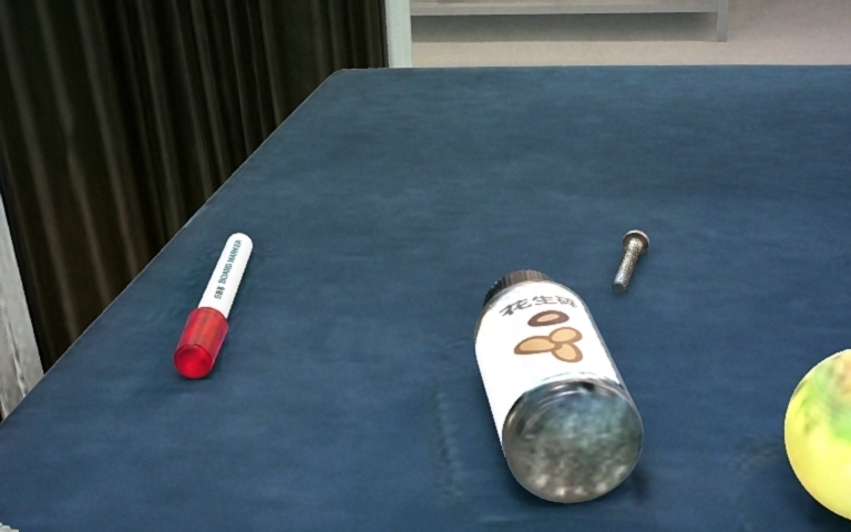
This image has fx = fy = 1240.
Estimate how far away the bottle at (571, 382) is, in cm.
51.7
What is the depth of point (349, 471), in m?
0.54
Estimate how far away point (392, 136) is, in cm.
90.8
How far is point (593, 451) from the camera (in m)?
0.49
